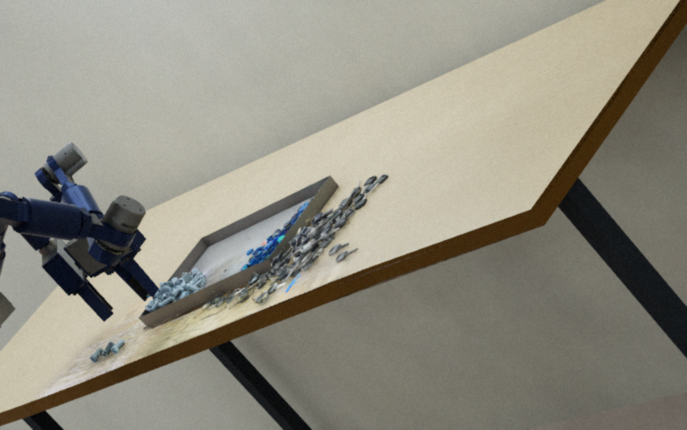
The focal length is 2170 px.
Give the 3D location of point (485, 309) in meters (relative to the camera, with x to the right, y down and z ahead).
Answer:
(0.323, 0.215, 4.943)

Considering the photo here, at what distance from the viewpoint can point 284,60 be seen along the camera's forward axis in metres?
4.716

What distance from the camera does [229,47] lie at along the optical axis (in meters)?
4.788

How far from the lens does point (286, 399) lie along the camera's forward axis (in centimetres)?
569.0

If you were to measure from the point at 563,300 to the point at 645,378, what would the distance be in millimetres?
256

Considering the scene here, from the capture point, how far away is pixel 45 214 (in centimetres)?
391.2

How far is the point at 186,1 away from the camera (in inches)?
187.38

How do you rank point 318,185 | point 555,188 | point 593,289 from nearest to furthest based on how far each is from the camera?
point 555,188
point 318,185
point 593,289

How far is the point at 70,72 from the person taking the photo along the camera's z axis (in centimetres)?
519.2

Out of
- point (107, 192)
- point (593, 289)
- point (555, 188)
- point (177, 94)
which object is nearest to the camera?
point (555, 188)

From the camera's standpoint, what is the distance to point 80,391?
4.553 meters

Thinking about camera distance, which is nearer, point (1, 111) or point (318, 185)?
point (318, 185)

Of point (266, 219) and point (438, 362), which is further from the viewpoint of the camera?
point (438, 362)

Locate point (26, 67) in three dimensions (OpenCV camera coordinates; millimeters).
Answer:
(-773, -358, 5281)

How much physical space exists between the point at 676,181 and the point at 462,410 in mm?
1177

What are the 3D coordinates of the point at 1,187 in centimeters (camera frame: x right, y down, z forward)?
(-90.6, -7.2, 573.7)

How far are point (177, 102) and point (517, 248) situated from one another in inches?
35.10

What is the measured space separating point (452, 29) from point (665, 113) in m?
0.472

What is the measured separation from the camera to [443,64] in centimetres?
444.1

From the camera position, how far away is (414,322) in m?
5.130

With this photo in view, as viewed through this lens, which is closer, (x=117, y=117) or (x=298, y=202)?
(x=298, y=202)

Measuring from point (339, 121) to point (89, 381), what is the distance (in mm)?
798

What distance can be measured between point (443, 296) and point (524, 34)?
92.9 cm
